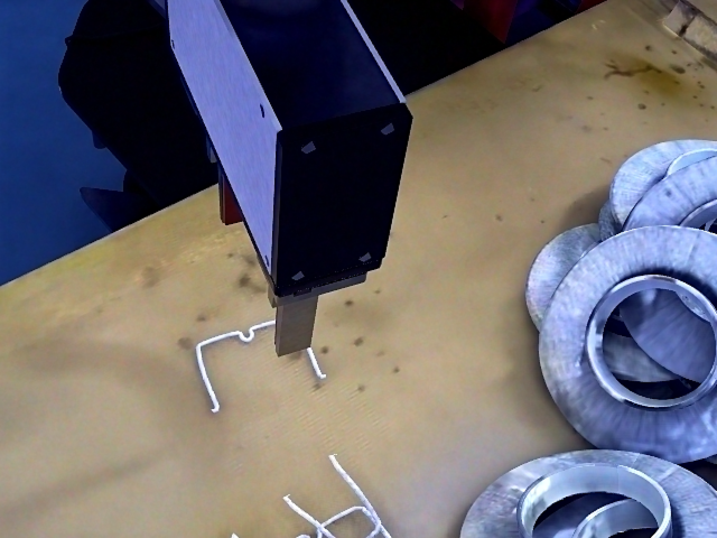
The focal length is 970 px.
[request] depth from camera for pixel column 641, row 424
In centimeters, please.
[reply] 50.8 centimeters
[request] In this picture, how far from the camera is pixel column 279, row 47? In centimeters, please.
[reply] 31.7 centimeters
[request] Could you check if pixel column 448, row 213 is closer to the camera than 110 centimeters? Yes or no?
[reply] yes
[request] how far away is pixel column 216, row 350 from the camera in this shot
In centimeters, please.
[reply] 53.2 centimeters
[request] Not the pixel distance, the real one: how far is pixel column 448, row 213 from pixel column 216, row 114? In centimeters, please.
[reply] 26.2 centimeters
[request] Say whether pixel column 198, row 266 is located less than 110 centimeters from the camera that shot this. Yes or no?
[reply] yes
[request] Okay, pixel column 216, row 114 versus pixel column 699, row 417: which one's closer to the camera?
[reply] pixel column 216, row 114
